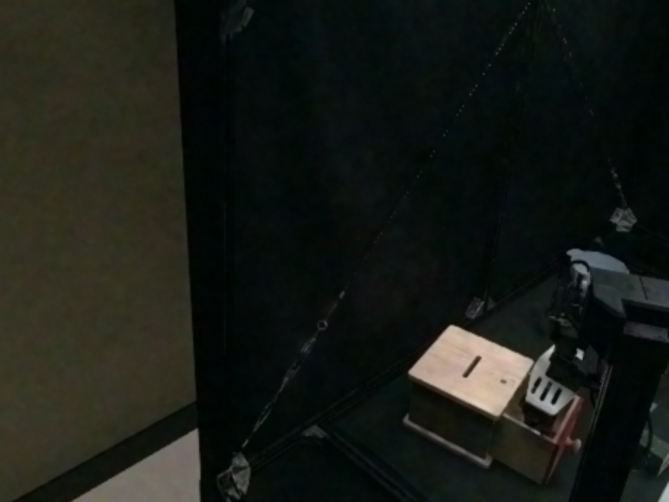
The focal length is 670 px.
camera range to the wooden box @ <453, 375> (m): 1.04
camera range to the spot at <602, 289> (m): 0.58
camera range to the spot at <527, 243> (m): 1.38
camera range to the spot at <107, 286> (m): 1.64
